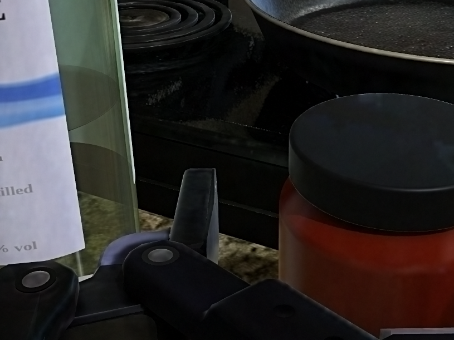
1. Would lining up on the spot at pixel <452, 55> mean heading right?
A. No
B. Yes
B
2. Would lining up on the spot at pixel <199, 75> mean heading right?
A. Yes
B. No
B
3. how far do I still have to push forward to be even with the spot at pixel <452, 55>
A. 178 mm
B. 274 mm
B
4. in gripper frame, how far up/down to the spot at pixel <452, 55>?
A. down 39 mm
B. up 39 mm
A
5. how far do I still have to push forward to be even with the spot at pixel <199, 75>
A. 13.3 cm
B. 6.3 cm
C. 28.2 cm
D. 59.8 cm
C
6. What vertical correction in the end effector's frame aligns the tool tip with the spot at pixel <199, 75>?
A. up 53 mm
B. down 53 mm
B
